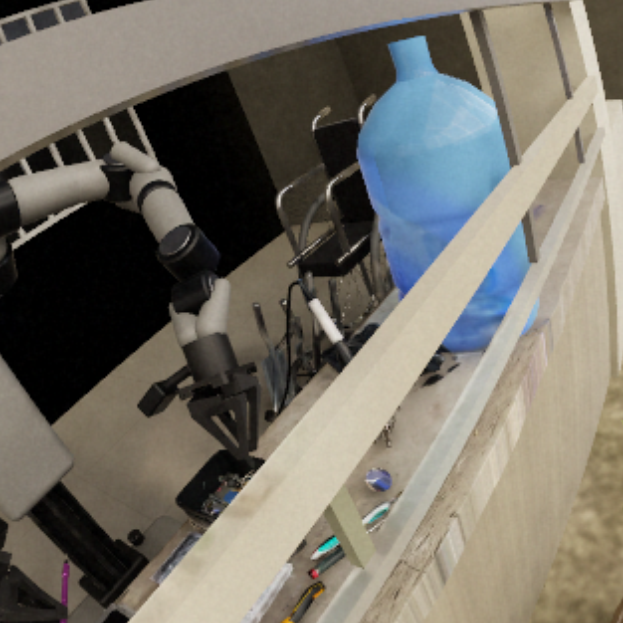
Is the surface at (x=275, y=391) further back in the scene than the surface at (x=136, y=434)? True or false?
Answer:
False
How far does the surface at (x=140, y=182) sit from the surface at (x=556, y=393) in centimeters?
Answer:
Roughly 85.2 cm
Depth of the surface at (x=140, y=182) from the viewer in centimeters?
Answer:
Roughly 74.8 cm
